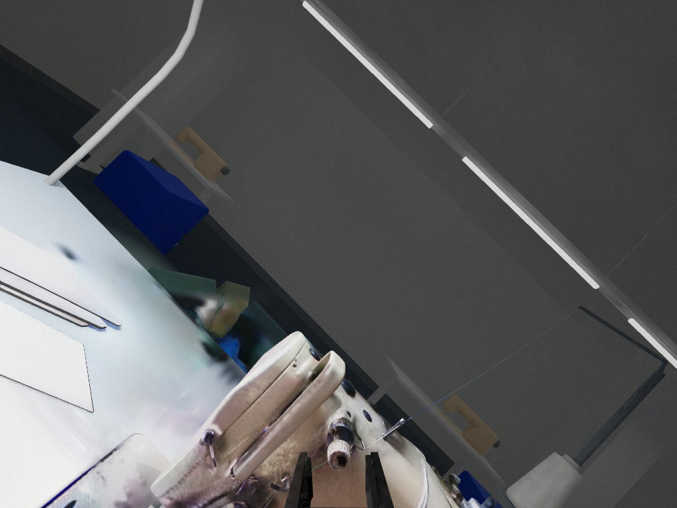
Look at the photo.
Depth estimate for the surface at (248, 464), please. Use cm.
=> Roughly 16.6 cm from the viewpoint.
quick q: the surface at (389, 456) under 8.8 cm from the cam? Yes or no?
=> No
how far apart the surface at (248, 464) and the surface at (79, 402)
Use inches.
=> Close to 9.6 in.
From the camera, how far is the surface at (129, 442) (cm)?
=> I'd estimate 29.5 cm.
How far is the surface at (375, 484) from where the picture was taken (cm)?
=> About 13.1 cm from the camera.
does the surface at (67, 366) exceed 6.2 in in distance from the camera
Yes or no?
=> Yes
